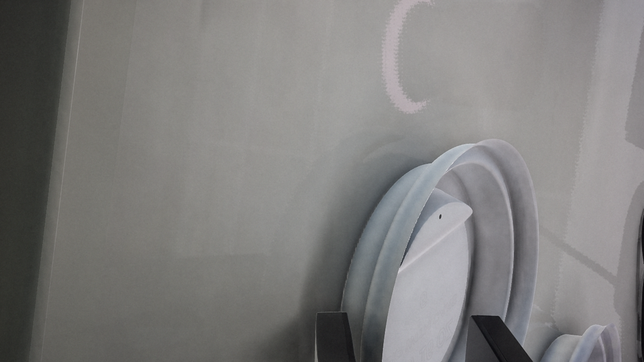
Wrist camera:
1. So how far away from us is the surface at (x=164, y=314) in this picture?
Close to 0.130 m.
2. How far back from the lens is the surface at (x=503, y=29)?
0.230 m.
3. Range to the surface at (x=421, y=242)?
It's roughly 0.187 m from the lens.
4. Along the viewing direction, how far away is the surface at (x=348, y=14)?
It's 0.162 m away.
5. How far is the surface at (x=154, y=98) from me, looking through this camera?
The surface at (x=154, y=98) sits about 0.122 m away.
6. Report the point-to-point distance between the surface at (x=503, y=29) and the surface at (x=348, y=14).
Somewhere around 0.085 m.
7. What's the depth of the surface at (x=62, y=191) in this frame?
0.110 m, roughly.
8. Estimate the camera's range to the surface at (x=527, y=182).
Approximately 0.217 m.
